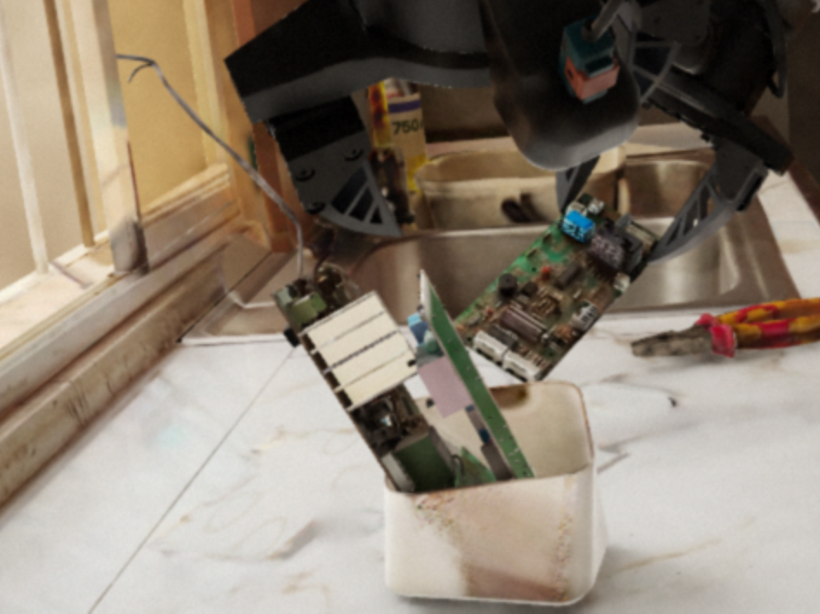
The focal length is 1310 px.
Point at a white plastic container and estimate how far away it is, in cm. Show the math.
Location: (549, 554)
Endpoints: (384, 492), (600, 492)
Span in pixels = 600 - 384 = 216 px
Physical span ≈ 10.4 cm
Depth = focal length · physical span / span in pixels = 1310 · 10.4 / 216 = 63.1 cm
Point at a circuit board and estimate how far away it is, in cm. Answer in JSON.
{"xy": [343, 341], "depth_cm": 61.3}
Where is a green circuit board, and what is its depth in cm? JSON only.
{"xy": [435, 360], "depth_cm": 59.1}
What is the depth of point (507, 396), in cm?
68.0
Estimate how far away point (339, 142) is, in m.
0.378
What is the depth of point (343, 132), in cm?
37.9
